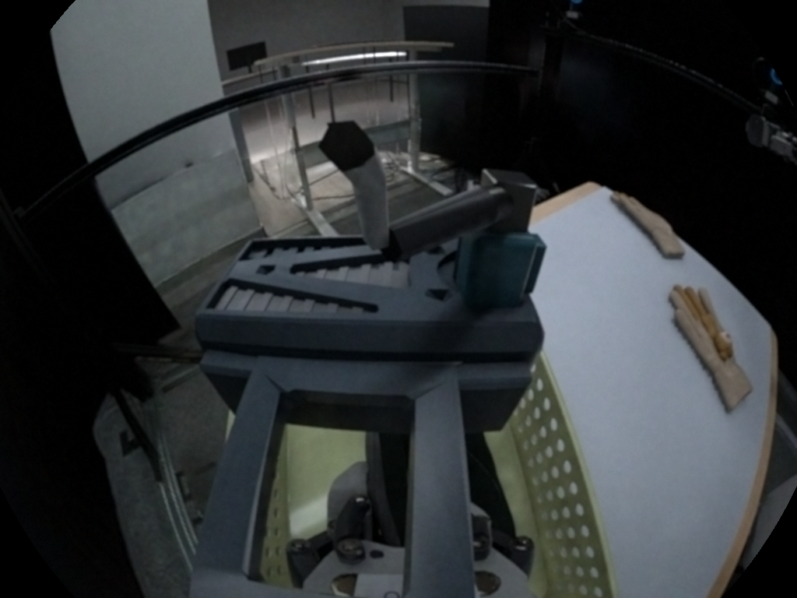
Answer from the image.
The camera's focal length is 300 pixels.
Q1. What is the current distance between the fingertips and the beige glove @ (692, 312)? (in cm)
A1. 43.9

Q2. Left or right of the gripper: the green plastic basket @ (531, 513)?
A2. right

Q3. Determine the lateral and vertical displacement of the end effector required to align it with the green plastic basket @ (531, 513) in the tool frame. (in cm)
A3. right 9.6 and down 4.8

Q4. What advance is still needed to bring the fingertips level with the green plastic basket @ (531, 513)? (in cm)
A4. 2.2

